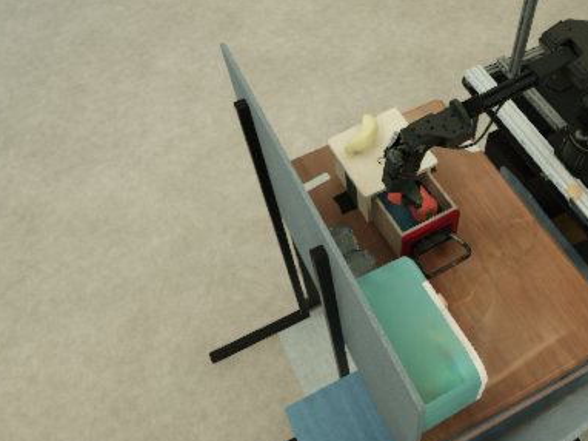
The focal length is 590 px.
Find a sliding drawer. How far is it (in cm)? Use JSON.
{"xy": [434, 238], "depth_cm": 100.5}
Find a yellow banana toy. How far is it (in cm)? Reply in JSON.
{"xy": [370, 136], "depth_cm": 104.2}
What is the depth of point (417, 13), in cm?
241.7
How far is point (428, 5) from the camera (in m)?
2.441
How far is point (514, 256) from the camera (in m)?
1.034
